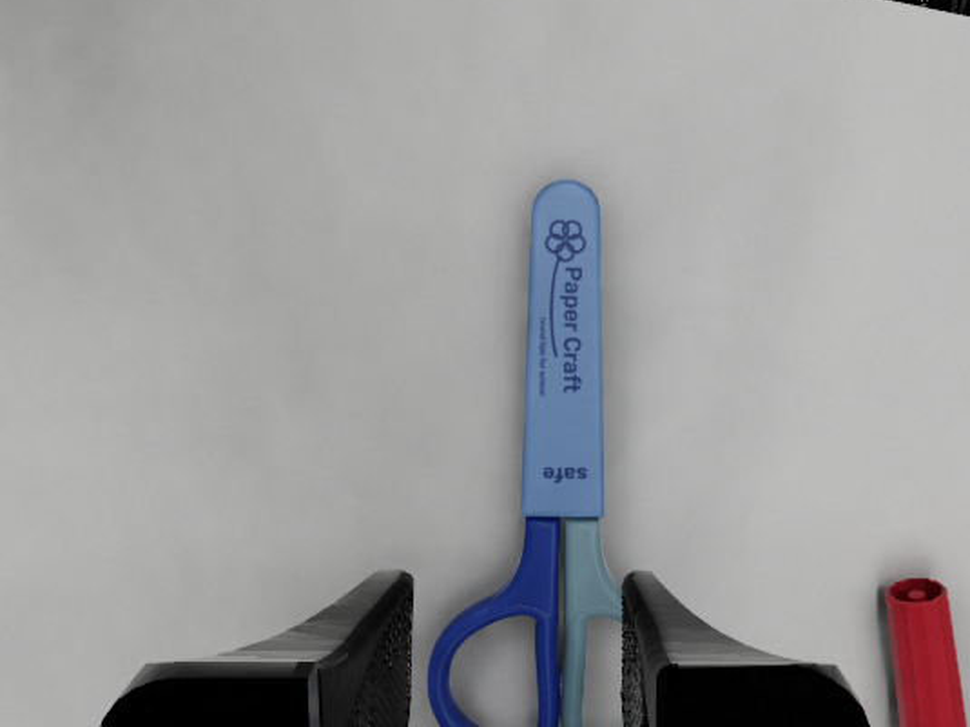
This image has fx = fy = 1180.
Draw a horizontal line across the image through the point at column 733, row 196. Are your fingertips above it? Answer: No.
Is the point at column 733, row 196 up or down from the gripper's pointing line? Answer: It's up.
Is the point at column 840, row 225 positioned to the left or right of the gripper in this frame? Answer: My answer: right.
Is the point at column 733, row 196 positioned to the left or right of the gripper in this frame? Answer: My answer: right.
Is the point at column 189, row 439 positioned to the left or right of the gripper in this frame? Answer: My answer: left.
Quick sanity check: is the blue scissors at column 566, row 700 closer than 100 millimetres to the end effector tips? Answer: yes
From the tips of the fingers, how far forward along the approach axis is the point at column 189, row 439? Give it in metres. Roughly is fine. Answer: 0.05 metres along the approach axis.
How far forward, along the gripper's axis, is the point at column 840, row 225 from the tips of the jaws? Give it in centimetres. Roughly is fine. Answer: Still 4 centimetres.
